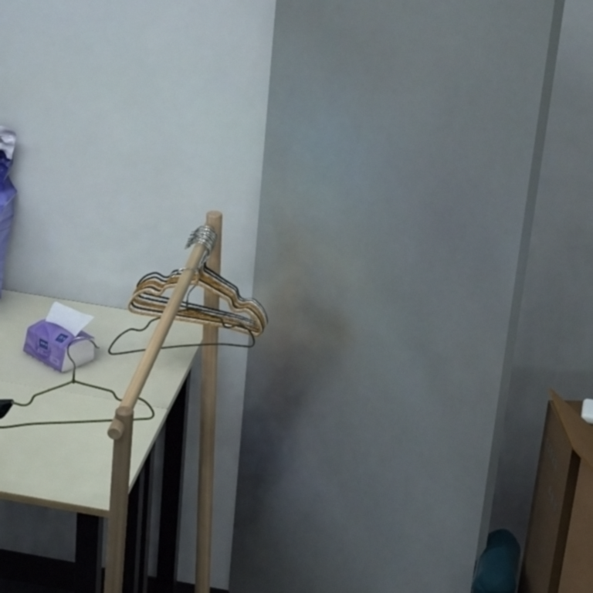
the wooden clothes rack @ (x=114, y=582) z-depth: 3.38 m
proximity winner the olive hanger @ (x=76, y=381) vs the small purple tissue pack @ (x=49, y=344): the olive hanger
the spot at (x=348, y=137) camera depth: 3.85 m
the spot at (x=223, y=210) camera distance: 4.17 m
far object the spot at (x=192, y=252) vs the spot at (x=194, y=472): the spot at (x=194, y=472)
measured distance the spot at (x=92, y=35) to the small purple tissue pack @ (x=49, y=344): 0.65 m
